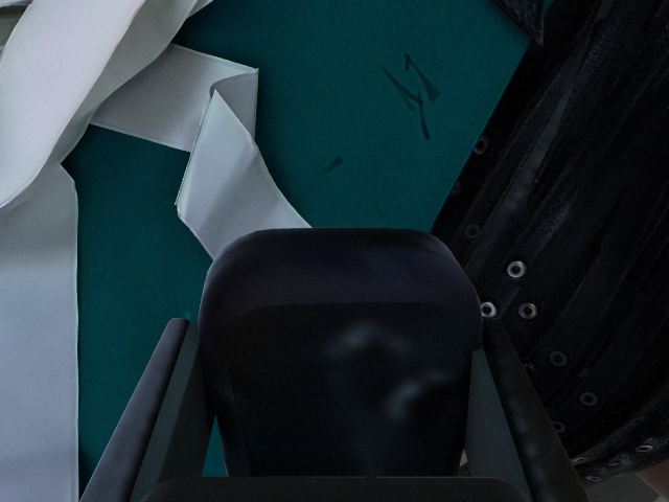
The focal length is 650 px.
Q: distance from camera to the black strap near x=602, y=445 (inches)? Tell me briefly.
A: Around 16.5 in.
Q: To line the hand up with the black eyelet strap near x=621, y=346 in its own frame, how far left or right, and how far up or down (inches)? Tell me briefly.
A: Go 6.8 in right and 6.2 in down.
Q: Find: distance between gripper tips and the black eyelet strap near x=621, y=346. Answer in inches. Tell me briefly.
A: The black eyelet strap near x=621, y=346 is 12.5 in away.
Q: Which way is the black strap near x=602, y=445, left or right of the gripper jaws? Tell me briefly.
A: Pretty sure it's right.
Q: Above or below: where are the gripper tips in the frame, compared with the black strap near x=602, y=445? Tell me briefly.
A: In the frame, the gripper tips are above the black strap near x=602, y=445.
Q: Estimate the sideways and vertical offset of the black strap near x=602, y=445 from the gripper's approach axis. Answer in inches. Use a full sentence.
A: It's 6.8 in right and 9.1 in down in the gripper's frame.
